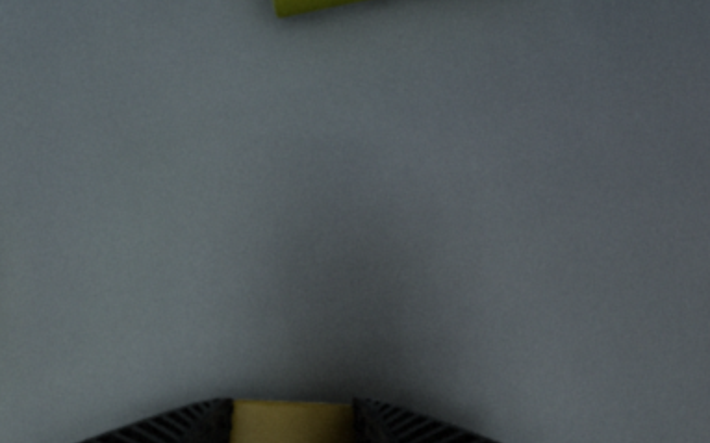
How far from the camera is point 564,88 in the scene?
170 mm

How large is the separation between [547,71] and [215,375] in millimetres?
137

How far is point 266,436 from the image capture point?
11.2 cm

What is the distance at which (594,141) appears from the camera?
164mm

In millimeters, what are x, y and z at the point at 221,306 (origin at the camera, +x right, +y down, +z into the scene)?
(-37, 24, 136)

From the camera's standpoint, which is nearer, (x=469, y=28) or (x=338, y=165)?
(x=338, y=165)

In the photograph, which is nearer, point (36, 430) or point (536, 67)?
point (36, 430)

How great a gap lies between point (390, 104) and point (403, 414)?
0.313 ft

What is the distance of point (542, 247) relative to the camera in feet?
0.495

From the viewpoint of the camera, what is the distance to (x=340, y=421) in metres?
0.115

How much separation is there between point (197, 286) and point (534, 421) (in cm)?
9.7

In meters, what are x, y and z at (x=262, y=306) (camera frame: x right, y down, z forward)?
(-0.026, 0.024, 0.137)

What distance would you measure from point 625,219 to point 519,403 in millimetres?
63

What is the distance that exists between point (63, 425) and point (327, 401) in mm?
69

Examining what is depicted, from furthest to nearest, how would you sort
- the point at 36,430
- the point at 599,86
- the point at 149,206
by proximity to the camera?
the point at 599,86, the point at 149,206, the point at 36,430

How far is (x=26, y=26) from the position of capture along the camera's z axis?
0.525 feet

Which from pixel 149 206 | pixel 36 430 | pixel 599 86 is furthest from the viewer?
pixel 599 86

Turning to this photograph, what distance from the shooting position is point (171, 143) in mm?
151

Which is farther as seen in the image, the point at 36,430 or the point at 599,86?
the point at 599,86

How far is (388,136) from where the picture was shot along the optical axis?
0.520ft

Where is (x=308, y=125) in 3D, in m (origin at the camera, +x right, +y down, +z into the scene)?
(-0.015, -0.029, 0.157)

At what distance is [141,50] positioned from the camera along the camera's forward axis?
161mm

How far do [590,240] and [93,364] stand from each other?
0.469 ft
